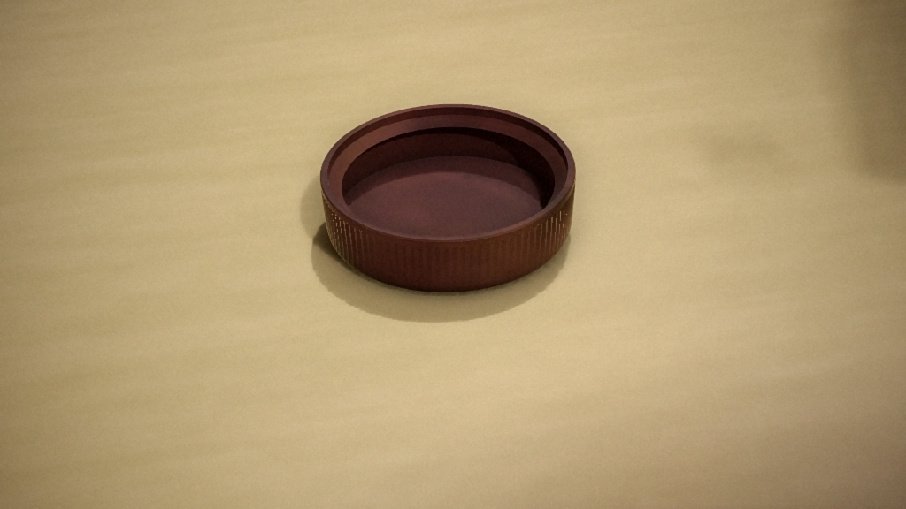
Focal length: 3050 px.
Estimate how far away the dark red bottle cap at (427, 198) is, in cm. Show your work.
Physical size ≈ 4.1 cm
Endpoints: (322, 198), (574, 198)
Apparent size = 574 - 322 = 252 px
Distance = focal length · physical size / apparent size = 3050 · 4.1 / 252 = 49.6 cm
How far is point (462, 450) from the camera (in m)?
0.45
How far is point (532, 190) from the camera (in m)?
0.51
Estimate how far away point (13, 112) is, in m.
0.54
